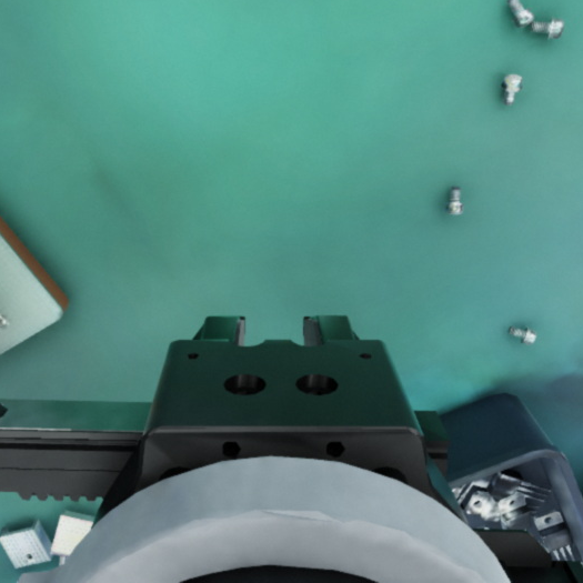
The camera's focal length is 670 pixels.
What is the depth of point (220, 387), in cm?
9.3
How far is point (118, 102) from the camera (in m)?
0.197
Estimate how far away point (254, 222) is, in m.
0.213
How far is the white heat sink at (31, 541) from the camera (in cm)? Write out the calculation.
Real size ≈ 1.7 cm
Endpoints: (4, 548), (48, 538)
Size in pixels = √((48 − 4)² + (548 − 538)²) = 45 px
Depth = focal length × real size ÷ size in pixels = 670 × 1.7 ÷ 45 = 25.3 cm
